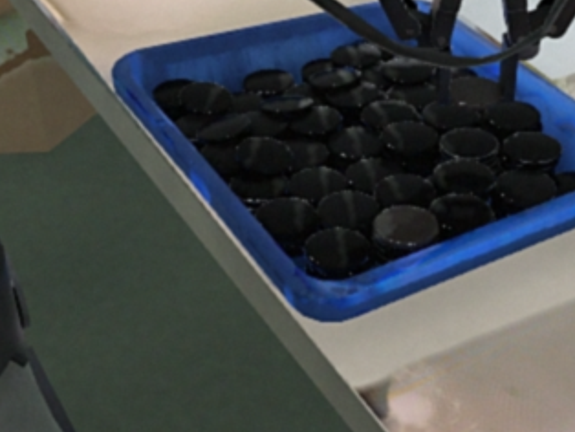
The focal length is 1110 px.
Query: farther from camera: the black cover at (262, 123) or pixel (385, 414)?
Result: The black cover at (262, 123).
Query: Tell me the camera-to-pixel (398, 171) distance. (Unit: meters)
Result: 0.691 m.
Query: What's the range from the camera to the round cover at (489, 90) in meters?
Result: 0.671 m.
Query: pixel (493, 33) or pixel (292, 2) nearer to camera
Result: Pixel (493, 33).
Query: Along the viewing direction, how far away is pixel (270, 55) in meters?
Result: 0.817 m.
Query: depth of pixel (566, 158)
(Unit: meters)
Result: 0.710 m.
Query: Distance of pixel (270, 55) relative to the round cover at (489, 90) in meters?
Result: 0.203 m.
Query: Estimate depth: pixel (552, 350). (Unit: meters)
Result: 0.590 m.
